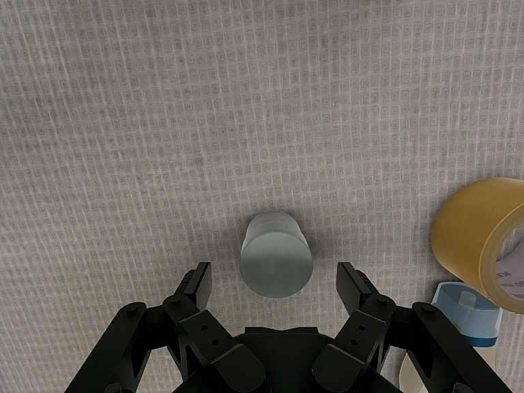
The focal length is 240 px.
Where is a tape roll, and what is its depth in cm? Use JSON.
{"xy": [491, 205], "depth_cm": 17.3}
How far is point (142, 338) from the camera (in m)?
0.109
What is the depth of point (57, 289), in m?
0.234
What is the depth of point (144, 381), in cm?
26.2
